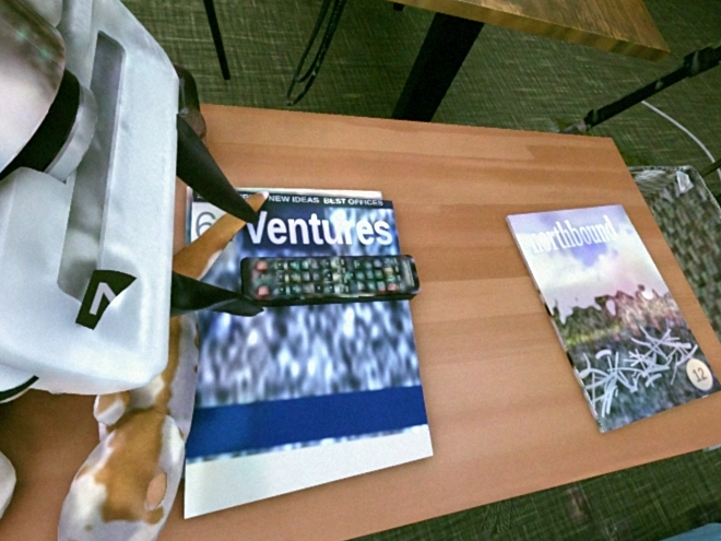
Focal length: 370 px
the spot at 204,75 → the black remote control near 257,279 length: 38.8 inches
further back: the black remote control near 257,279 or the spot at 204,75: The spot at 204,75
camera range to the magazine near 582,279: 17.9 inches
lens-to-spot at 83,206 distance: 6.0 inches
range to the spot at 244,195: 14.6 inches
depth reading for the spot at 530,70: 59.6 inches
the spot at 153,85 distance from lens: 8.4 inches
